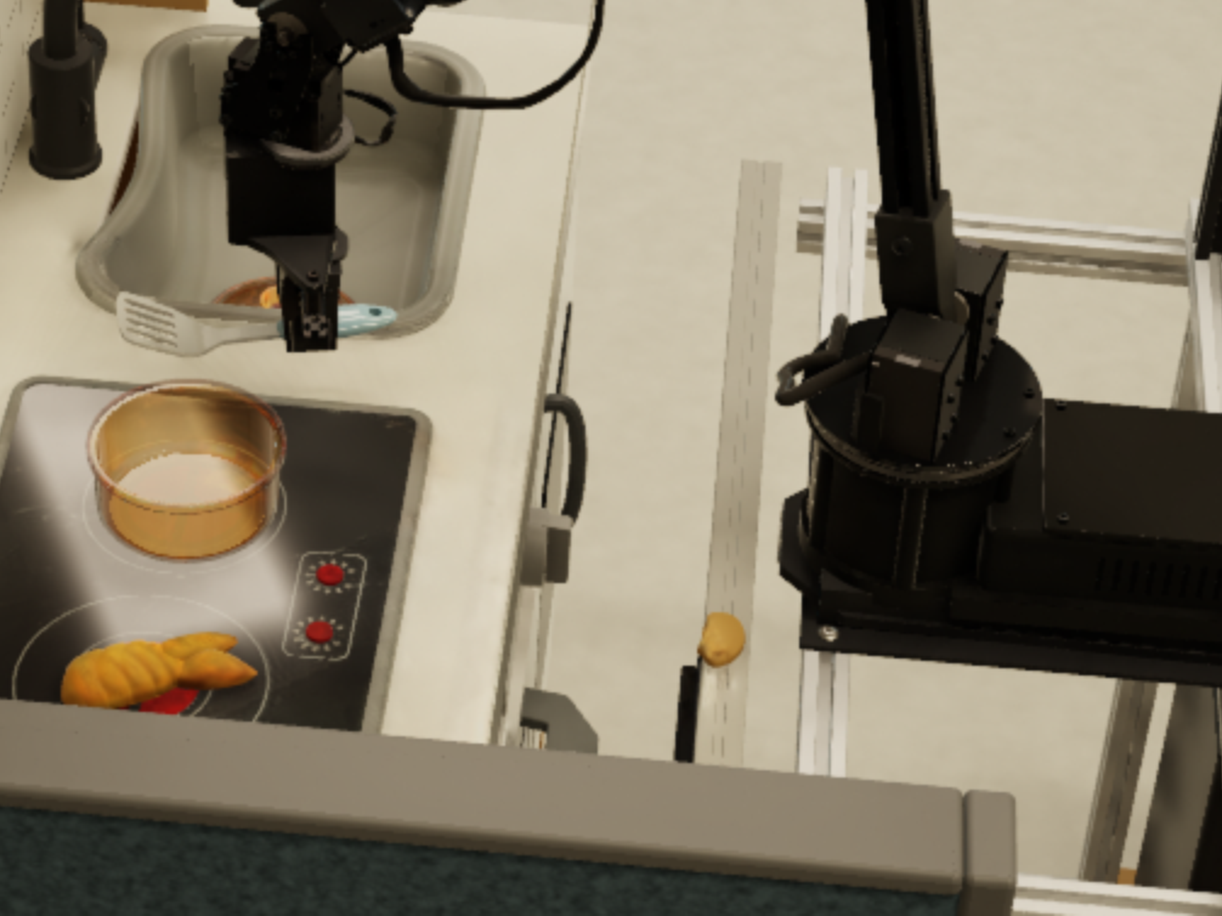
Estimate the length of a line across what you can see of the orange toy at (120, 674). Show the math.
Real size: about 7.3 cm
Opposite edges: (60, 686), (230, 654)
Apparent size = sqrt((230 - 60)^2 + (686 - 654)^2) = 173 px
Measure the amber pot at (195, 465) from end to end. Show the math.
Real size: about 8.2 cm
Opposite edges: (90, 471), (279, 471)
Apparent size = 279 - 90 = 189 px
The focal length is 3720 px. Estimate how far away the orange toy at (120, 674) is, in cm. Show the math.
Distance = focal length * real size / apparent size = 3720 * 7.3 / 173 = 157.0 cm
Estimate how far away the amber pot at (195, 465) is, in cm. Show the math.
Distance = focal length * real size / apparent size = 3720 * 8.2 / 189 = 161.4 cm
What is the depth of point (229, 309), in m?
1.769
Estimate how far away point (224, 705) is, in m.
1.569
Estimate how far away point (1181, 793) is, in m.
1.955
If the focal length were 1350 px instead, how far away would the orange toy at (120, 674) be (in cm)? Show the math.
Distance = focal length * real size / apparent size = 1350 * 7.3 / 173 = 57.0 cm
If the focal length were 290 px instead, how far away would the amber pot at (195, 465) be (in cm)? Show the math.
Distance = focal length * real size / apparent size = 290 * 8.2 / 189 = 12.6 cm
